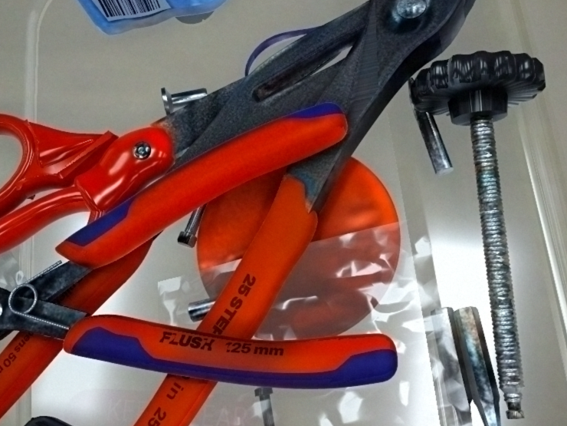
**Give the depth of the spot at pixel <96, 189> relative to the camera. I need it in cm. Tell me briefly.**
Estimated at 23.6 cm.

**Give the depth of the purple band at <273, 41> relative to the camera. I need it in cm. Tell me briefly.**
Estimated at 25.3 cm.

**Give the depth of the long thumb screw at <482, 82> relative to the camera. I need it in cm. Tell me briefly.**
Estimated at 20.3 cm.

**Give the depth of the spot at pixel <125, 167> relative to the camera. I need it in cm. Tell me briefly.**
Estimated at 23.7 cm.

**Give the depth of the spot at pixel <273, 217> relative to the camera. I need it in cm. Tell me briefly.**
Estimated at 21.3 cm.

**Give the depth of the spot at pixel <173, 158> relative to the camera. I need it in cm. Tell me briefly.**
Estimated at 24.1 cm.

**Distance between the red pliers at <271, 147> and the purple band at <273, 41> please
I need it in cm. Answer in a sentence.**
They're about 6.0 cm apart.

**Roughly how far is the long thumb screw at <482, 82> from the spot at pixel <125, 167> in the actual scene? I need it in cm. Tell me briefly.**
About 11.0 cm.

